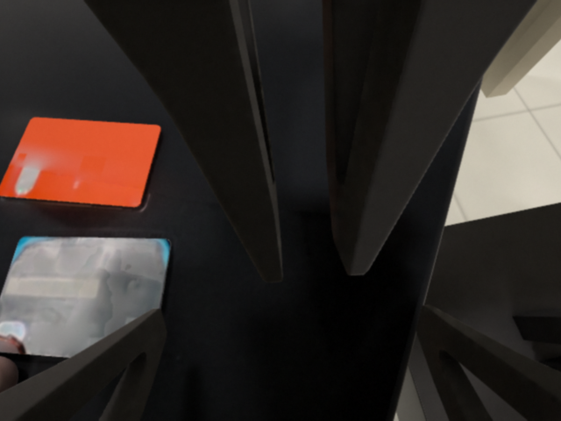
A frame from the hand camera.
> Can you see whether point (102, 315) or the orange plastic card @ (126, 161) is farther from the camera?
The orange plastic card @ (126, 161) is deeper.
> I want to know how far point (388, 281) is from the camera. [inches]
5 in from the camera.
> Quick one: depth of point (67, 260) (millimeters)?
Approximately 137 mm.
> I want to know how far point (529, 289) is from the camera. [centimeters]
It's roughly 62 cm from the lens.
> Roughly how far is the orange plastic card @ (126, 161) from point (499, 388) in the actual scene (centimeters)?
I get 19 cm.
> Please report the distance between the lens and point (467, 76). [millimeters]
Depth: 23 mm.
